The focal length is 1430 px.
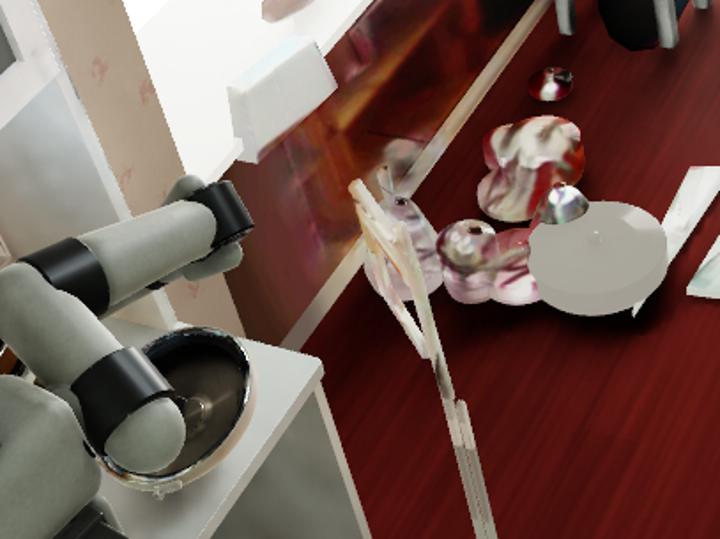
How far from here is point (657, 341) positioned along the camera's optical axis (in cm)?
308.1

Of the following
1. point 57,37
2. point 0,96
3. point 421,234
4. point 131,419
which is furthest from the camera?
point 421,234

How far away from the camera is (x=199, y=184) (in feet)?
5.269

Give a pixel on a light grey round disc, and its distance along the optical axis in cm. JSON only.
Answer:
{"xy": [575, 262], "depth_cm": 318.8}

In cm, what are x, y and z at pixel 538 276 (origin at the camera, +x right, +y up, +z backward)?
(39.8, -1.6, -319.3)

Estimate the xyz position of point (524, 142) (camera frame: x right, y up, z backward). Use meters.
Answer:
(0.402, 0.311, -3.504)

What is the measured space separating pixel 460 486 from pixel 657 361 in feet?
1.681

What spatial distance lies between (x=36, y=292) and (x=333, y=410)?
177.9 centimetres

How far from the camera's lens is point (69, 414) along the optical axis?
133.4 centimetres

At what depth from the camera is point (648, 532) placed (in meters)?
2.715

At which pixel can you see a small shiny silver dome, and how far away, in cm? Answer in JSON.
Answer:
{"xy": [561, 195], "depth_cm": 330.3}

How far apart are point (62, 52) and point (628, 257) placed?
1368 millimetres

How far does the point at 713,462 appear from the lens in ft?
9.213

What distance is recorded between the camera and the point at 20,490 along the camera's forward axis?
1300 millimetres

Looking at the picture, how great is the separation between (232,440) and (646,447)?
119.7cm

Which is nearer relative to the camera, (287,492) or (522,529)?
(287,492)

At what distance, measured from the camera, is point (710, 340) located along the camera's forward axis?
3.053 m

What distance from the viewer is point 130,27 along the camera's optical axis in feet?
8.405

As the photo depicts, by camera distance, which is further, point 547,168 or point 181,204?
point 547,168
